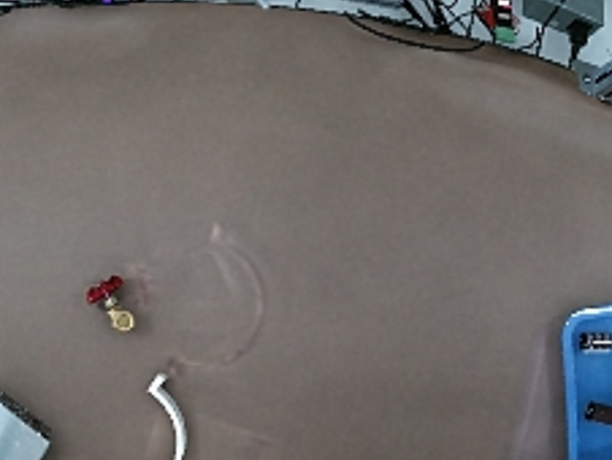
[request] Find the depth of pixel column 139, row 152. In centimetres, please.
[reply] 68.0
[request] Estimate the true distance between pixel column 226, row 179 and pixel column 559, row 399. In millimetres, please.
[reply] 556
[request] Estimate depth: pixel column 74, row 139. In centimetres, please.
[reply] 67.7
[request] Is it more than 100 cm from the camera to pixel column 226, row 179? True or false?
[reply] false
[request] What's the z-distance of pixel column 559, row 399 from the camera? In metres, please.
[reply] 0.678
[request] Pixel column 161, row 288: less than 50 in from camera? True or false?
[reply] true
